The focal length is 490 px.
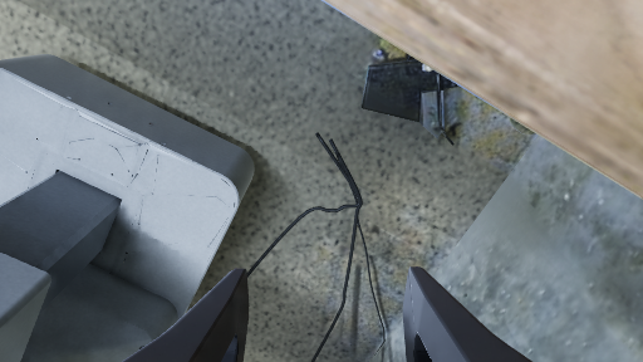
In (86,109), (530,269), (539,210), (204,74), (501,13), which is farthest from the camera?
(204,74)

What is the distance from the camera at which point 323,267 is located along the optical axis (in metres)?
1.193

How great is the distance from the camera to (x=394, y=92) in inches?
39.98

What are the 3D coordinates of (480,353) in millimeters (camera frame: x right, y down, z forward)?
(23, 25, 71)

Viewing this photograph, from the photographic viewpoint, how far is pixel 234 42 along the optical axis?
1028 millimetres

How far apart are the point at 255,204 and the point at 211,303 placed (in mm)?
1061

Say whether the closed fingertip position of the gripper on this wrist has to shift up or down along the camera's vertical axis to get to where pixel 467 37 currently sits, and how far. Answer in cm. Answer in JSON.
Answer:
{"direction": "up", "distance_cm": 8.0}

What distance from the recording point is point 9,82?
807mm

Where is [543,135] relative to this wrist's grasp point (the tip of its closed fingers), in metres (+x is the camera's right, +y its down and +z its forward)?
(0.089, -0.044, 0.085)

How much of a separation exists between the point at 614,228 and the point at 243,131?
2.397ft

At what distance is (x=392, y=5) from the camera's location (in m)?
0.184

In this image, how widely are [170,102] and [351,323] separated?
0.690 m

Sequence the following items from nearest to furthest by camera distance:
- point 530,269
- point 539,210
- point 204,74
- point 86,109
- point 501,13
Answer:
point 501,13
point 86,109
point 530,269
point 539,210
point 204,74

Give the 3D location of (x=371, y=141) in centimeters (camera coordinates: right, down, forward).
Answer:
(11.0, -8.8, 109.1)

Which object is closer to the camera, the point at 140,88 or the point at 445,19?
the point at 445,19

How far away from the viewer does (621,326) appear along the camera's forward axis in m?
0.649

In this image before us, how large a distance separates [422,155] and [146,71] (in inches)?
24.74

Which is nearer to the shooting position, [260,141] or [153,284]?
[153,284]

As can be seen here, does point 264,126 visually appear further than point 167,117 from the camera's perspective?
Yes

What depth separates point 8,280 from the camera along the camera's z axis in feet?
1.856

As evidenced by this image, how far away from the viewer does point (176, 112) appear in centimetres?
107.8

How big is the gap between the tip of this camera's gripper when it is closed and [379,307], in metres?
1.158

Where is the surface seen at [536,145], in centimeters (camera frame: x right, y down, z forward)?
(46.8, -7.8, 106.6)

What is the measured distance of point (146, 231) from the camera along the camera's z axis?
34.97 inches

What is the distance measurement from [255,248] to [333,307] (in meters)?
0.248

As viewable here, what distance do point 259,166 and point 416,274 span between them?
1025 mm

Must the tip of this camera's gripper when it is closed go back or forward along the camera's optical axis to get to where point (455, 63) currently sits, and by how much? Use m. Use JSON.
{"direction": "forward", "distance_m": 0.076}
